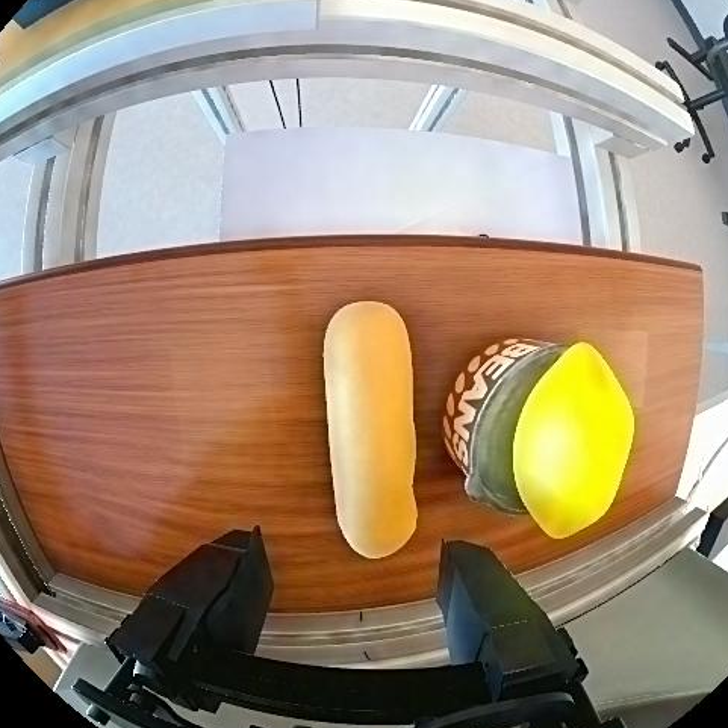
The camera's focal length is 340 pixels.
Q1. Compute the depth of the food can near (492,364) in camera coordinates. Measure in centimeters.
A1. 11.0 centimeters

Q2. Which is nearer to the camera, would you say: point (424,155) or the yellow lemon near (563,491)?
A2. The yellow lemon near (563,491)

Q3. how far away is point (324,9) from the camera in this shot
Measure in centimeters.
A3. 6.4 centimeters

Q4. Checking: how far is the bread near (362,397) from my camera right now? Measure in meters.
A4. 0.093 meters

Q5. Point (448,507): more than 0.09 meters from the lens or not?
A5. Yes

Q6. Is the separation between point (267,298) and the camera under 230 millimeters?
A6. Yes

